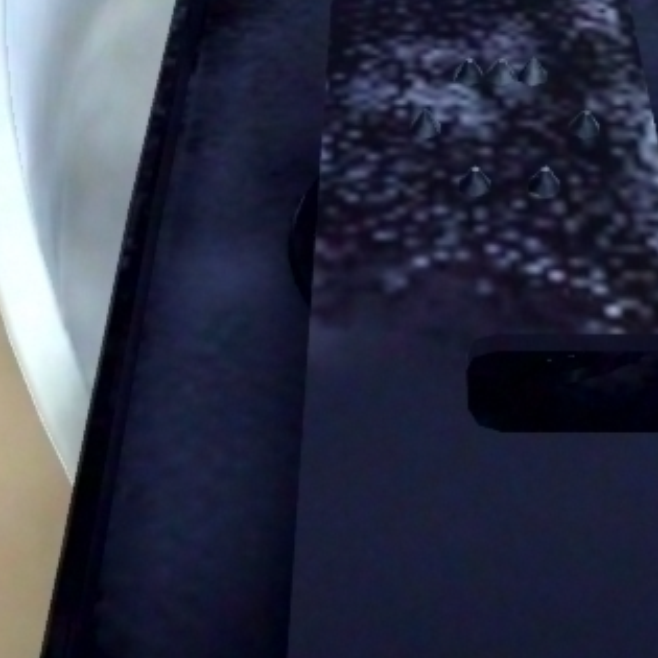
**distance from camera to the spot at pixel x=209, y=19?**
140 millimetres, roughly.

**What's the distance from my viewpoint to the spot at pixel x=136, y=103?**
About 201 millimetres.

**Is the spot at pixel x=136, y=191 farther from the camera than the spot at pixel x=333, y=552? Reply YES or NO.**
YES

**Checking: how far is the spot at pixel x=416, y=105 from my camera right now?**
Estimated at 109 millimetres.

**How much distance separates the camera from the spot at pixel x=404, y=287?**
Around 94 millimetres.

